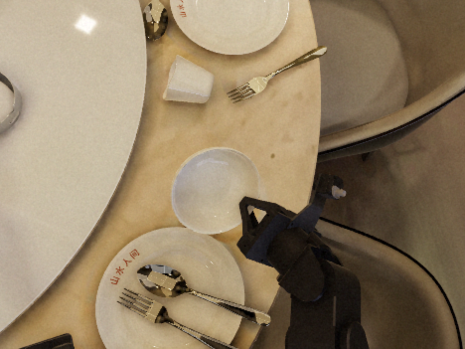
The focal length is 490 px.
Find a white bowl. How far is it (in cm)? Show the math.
Location: (227, 182)
Opposite edges: (187, 228), (240, 151)
Apparent span = sqrt((240 - 187)**2 + (228 - 151)**2) = 93 px
Actual span ~ 11.9 cm
Depth = focal length * actual span / apparent span = 490 * 11.9 / 93 = 62.7 cm
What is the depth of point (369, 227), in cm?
159.2
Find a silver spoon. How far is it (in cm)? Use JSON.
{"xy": [154, 283], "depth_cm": 70.6}
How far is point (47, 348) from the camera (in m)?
0.538
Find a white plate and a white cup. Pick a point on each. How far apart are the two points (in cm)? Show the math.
White plate: at (222, 14), depth ~ 85.6 cm
White cup: at (194, 85), depth ~ 75.9 cm
Offset across the image ~ 13.5 cm
Depth offset = 85.6 - 75.9 = 9.7 cm
Total distance = sqrt(offset across the image**2 + depth offset**2) = sqrt(13.5**2 + 9.7**2) = 16.6 cm
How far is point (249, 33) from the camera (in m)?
0.854
